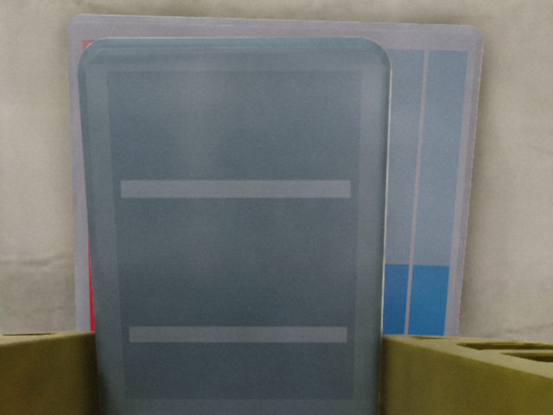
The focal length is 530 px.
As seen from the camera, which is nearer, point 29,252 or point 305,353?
point 305,353

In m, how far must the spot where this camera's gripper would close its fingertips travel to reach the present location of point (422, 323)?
0.066

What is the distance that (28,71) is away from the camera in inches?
5.37

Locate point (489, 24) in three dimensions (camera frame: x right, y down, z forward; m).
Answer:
(0.054, -0.046, 0.133)

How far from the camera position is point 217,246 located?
0.066 meters

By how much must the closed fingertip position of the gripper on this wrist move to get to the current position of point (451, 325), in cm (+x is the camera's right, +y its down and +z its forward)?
(4.9, 0.5, 5.0)

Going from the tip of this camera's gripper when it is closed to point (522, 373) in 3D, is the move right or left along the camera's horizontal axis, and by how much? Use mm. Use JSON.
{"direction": "right", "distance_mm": 21}

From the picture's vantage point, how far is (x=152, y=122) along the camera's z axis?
63 millimetres

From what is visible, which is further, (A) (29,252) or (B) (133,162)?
(A) (29,252)

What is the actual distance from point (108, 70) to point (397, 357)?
48 mm

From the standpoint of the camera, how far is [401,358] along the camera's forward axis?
0.061 metres

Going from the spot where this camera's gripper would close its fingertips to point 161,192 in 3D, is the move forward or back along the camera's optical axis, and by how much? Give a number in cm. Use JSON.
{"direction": "back", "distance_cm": 1.7}

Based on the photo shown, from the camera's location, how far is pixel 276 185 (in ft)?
0.211

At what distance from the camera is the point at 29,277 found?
145 mm

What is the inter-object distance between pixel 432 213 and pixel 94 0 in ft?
0.328

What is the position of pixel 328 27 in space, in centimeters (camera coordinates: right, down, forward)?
(1.2, -4.1, 12.1)

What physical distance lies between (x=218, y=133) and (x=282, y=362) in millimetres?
31

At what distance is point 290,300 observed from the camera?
0.220ft

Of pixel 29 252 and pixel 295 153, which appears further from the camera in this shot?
pixel 29 252

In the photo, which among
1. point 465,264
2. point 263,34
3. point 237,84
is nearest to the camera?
point 237,84

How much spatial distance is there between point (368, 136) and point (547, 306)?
4.31 inches

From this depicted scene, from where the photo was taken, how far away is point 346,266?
6.6cm

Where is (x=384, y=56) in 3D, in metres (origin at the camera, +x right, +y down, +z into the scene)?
(0.013, -0.018, 0.062)

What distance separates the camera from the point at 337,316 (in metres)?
0.067

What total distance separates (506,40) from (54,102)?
0.118m

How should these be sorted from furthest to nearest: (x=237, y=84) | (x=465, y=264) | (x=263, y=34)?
1. (x=465, y=264)
2. (x=263, y=34)
3. (x=237, y=84)

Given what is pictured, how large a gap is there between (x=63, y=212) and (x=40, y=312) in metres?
0.030
